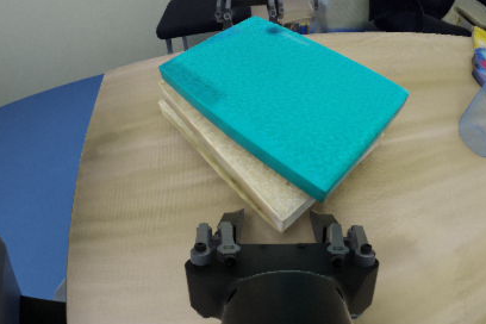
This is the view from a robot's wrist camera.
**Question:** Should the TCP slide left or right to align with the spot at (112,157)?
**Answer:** Pretty sure it's left.

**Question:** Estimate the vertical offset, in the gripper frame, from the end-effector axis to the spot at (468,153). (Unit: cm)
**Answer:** It's 4.8cm up in the gripper's frame.

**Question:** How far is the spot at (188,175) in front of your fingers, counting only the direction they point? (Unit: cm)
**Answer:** 3.8cm from the fingertips.

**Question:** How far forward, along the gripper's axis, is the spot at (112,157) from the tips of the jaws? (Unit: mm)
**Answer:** 53mm ahead.

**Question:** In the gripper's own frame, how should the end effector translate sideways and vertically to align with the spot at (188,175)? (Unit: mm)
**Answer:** Go 89mm left and 24mm up.

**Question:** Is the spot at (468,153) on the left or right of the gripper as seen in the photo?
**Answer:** Pretty sure it's right.

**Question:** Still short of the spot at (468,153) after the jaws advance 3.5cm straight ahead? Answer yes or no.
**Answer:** yes

